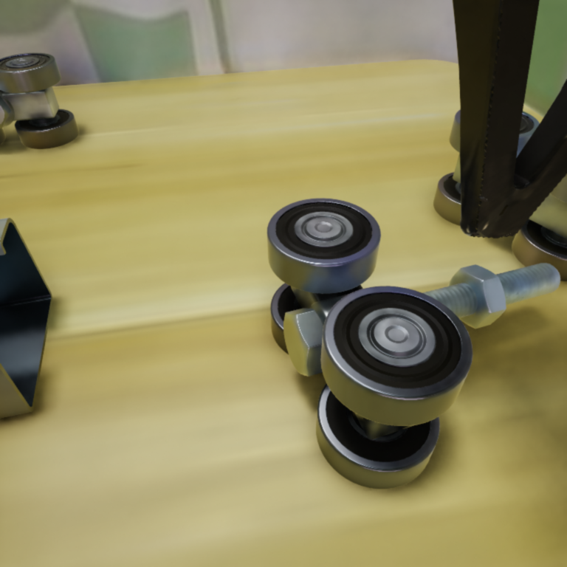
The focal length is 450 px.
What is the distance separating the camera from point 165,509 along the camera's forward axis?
0.407 ft

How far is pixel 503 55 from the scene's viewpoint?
0.076 m

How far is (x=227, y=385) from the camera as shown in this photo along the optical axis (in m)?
0.153

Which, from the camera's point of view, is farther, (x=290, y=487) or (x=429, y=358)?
(x=290, y=487)

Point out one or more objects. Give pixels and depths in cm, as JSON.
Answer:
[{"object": "metal roller", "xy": [390, 359], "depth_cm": 10.3}]

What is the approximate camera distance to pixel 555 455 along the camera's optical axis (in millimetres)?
134

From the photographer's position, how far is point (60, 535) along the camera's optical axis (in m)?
0.119

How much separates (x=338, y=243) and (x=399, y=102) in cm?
23.9

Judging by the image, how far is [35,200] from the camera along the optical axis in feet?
0.785

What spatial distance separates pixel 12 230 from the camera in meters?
0.159

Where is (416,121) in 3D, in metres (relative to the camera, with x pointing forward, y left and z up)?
(0.306, -0.090, 0.110)

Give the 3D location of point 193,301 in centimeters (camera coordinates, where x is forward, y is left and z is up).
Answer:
(18.3, 3.7, -0.7)

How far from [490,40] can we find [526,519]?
4.62 inches

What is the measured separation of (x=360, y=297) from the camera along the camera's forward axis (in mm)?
118

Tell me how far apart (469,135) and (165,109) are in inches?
11.10

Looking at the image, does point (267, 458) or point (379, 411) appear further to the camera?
point (267, 458)

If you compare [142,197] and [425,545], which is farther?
[142,197]

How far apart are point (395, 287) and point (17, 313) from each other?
14.6cm
